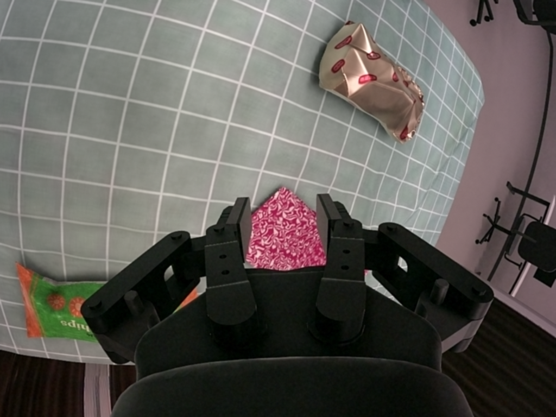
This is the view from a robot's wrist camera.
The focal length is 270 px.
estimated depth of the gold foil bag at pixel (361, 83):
237 mm
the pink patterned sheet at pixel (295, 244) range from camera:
326 mm
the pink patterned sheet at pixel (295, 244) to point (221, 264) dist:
247 mm
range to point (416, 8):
285 mm
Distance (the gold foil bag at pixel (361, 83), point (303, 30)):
83 mm
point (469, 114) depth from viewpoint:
434 mm
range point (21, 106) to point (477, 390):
884 mm
